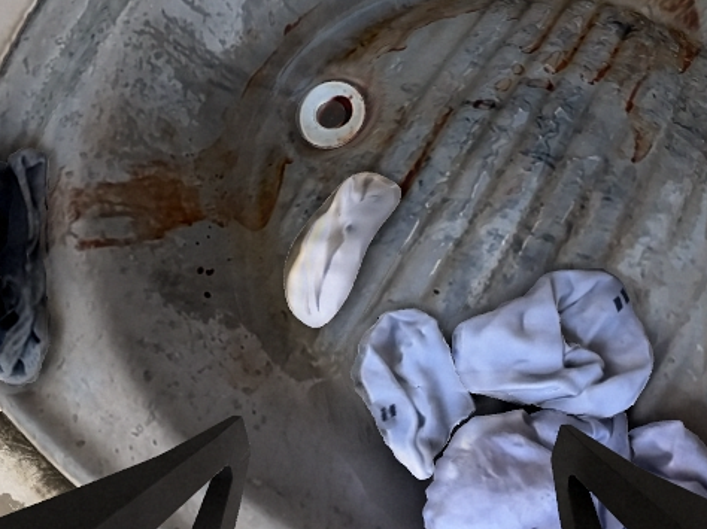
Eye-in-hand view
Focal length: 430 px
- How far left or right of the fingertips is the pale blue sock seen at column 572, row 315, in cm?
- Right by 10.8 cm.
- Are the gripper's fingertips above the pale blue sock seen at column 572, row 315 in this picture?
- No.
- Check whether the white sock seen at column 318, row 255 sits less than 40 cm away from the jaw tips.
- Yes.
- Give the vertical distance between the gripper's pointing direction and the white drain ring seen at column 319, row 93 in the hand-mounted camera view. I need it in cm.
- Up by 11.0 cm.
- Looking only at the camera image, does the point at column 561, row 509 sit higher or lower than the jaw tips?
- Lower.
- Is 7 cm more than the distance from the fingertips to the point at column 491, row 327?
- No.
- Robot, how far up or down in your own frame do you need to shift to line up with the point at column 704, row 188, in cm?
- Up by 5.4 cm.
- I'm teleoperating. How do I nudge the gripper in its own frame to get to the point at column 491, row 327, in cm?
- Right by 5.3 cm, down by 4.3 cm, forward by 15.0 cm.
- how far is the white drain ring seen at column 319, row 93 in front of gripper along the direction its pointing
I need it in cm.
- 31.0 cm.
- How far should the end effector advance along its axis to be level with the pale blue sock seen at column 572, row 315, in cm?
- 15.3 cm.
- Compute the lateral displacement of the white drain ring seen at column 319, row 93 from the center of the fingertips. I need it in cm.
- Left by 8.0 cm.
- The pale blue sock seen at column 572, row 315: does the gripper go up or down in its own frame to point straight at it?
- Down.
